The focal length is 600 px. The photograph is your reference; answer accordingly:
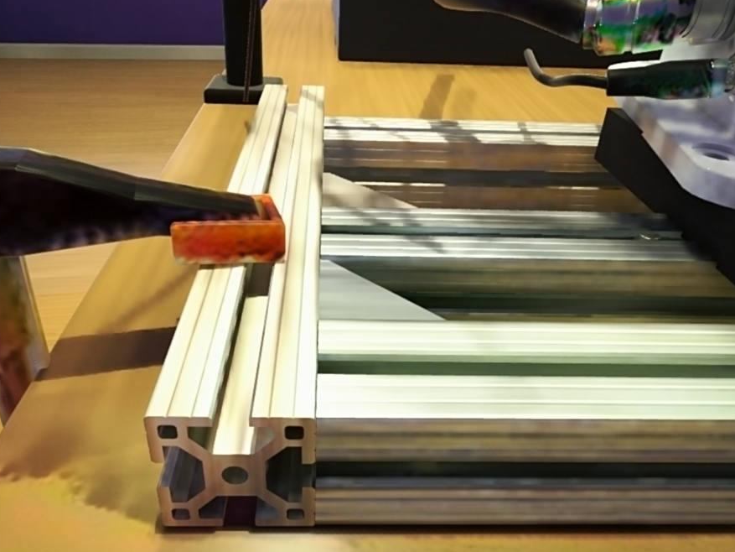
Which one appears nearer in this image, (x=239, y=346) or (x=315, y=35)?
(x=239, y=346)

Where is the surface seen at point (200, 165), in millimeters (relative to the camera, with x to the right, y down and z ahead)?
(-101, -67, 357)

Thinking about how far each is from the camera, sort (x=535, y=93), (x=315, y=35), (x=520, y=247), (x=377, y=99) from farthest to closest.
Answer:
(x=315, y=35)
(x=535, y=93)
(x=377, y=99)
(x=520, y=247)

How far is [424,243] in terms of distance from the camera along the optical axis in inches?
8.12

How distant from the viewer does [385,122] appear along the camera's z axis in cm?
32.1

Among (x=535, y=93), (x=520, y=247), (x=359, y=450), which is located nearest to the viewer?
(x=359, y=450)

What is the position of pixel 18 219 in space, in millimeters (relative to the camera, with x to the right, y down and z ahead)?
(-98, -16, 165)

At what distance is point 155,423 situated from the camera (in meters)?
0.132

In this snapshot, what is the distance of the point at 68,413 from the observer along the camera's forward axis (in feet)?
0.595

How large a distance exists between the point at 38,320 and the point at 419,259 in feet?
0.413

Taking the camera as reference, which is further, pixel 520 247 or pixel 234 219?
pixel 520 247

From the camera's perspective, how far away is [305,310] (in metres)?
0.169

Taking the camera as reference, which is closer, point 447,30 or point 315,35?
point 447,30

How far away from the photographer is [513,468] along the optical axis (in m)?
0.159

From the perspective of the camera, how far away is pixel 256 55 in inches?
18.49

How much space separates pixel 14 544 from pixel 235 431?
60mm

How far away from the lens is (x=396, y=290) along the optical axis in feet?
0.675

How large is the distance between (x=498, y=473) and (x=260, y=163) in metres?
0.167

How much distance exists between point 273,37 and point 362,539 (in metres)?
0.682

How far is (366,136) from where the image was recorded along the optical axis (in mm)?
301

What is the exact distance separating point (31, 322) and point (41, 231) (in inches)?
1.47

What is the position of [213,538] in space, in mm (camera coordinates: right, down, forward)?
(-38, 65, 149)

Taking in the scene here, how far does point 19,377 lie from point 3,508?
0.058 metres
